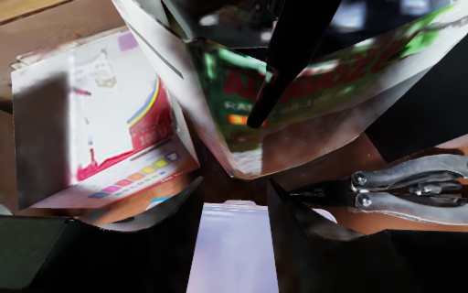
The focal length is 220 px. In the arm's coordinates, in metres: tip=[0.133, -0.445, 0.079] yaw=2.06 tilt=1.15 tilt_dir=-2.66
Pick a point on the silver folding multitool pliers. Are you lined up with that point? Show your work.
Silver folding multitool pliers: pixel (438, 168)
Where the gripper would land if it went straight down: (236, 186)
Error right in the image ≈ 0.160 m
Error up in the image ≈ 0.015 m
Image right, in the arm's axes = (cos(yaw), sin(yaw)) = (cos(2.06), sin(2.06)) = (-0.470, 0.883)
Image up, in the arm's axes = (-sin(yaw), cos(yaw)) = (-0.883, -0.470)
Move = error right · image right + error up · image up = 0.160 · (-0.470, 0.883) + 0.015 · (-0.883, -0.470) = (-0.088, 0.134) m
New position = tip + move = (0.133, -0.445) + (-0.088, 0.134) = (0.045, -0.311) m
Length of the move = √((-0.088)² + 0.134²) = 0.160 m
Lined up (within 0.02 m)? 0.160 ≥ 0.02, so no
